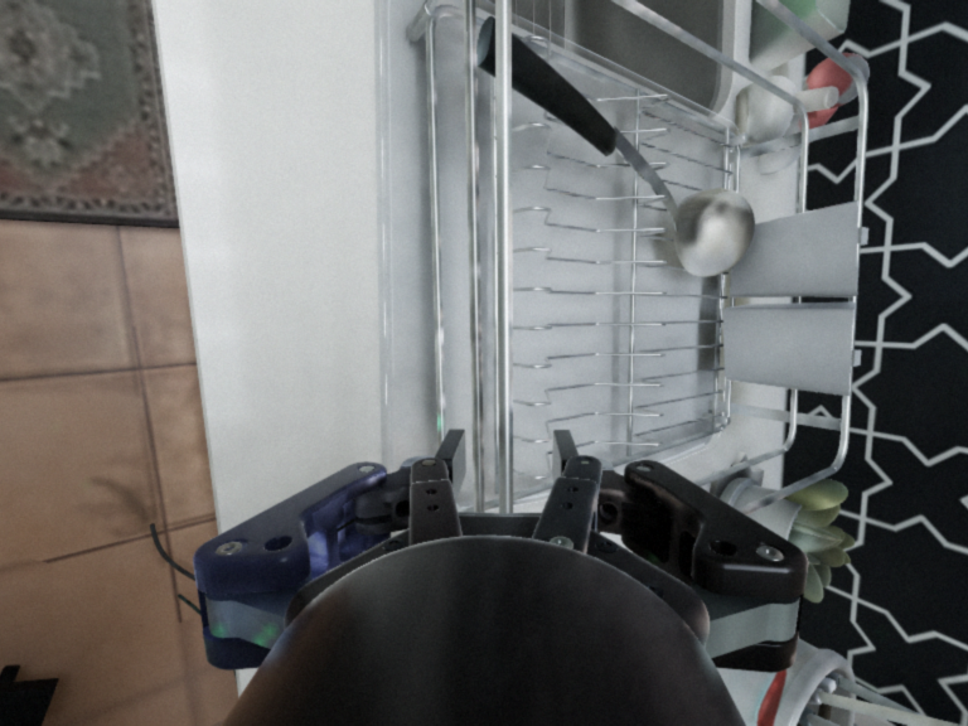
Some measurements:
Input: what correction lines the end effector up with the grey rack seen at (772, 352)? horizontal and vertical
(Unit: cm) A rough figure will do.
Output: Right 24 cm, up 1 cm
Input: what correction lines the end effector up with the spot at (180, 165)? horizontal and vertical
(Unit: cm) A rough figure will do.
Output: Left 16 cm, up 13 cm
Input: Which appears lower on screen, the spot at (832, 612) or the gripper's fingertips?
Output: The spot at (832, 612)
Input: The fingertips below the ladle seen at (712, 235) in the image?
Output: Yes
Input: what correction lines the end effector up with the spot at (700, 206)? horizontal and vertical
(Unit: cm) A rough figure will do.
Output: Right 16 cm, up 13 cm
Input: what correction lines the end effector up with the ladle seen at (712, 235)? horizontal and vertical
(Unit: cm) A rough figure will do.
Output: Right 17 cm, up 11 cm
